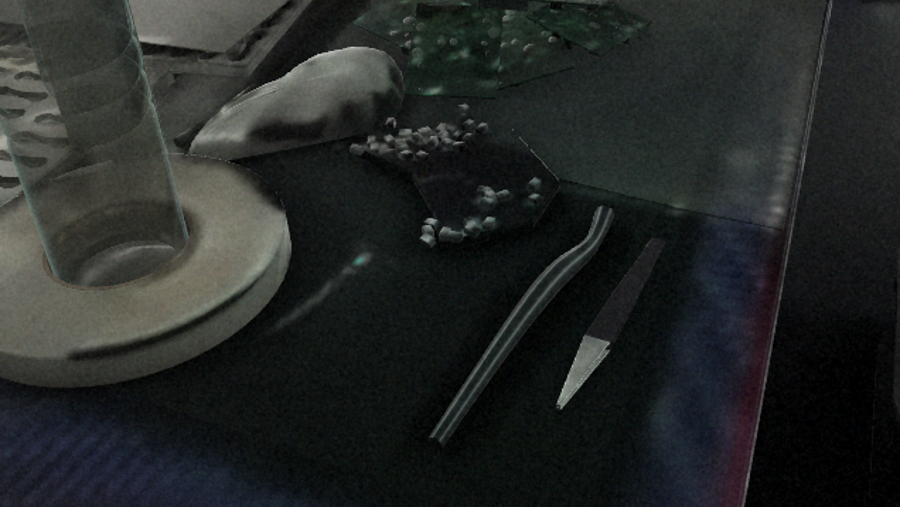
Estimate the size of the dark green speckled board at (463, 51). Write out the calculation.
True size ≈ 5.6 cm
Endpoints: (410, 47), (499, 55)
Size in pixels = √((499 − 410)² + (55 − 47)²) = 89 px
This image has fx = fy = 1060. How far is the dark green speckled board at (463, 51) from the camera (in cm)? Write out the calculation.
Distance = focal length × true size ÷ size in pixels = 1060 × 5.6 ÷ 89 = 66.7 cm
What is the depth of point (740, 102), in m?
0.64
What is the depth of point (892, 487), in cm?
112.5
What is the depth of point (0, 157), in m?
0.60
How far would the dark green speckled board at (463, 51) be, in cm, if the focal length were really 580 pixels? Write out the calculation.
Distance = focal length × true size ÷ size in pixels = 580 × 5.6 ÷ 89 = 36.5 cm
